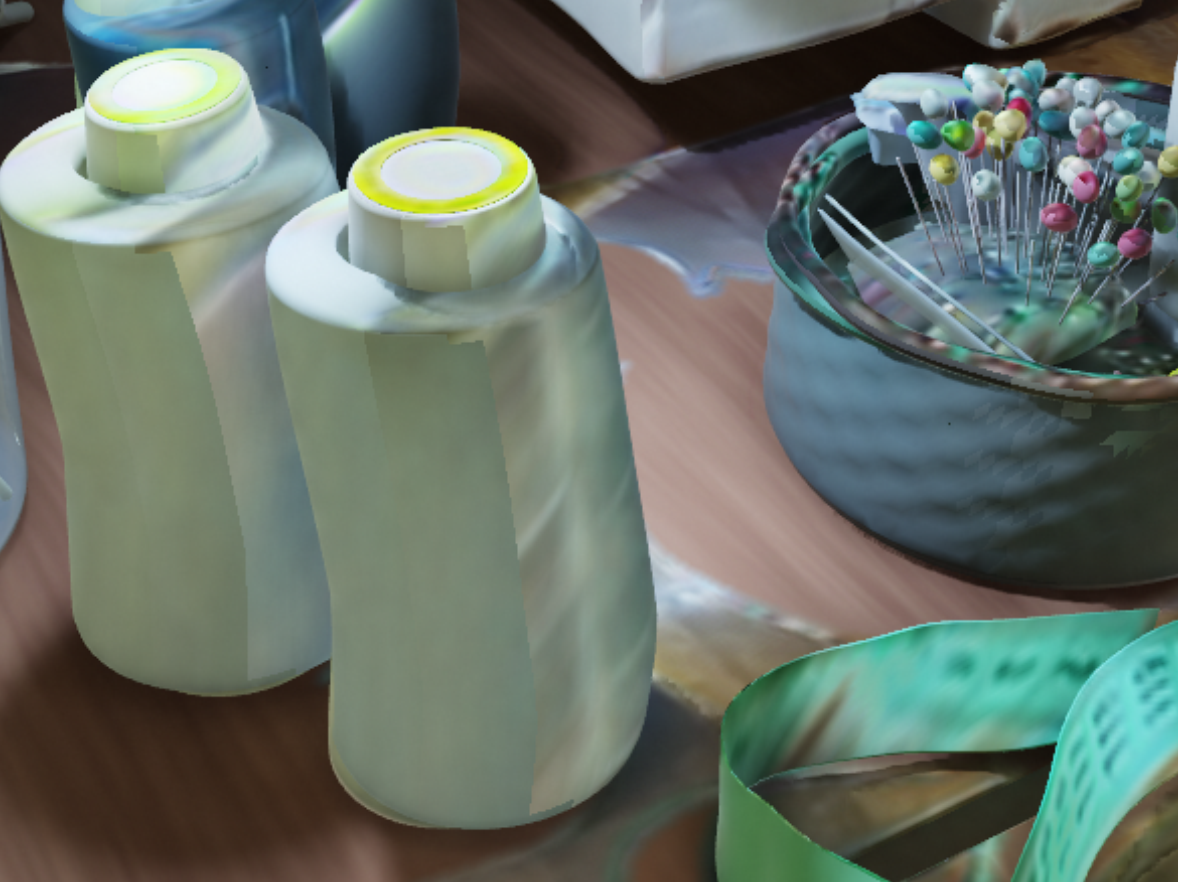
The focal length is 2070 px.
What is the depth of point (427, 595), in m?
0.32
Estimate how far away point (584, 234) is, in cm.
31.6
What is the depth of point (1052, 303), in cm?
40.6
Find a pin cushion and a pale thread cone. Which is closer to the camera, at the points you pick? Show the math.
Pin cushion: pixel (951, 262), depth ≈ 42.0 cm
Pale thread cone: pixel (494, 409), depth ≈ 30.5 cm
Comparison: 30.5 < 42.0
Closer: pale thread cone
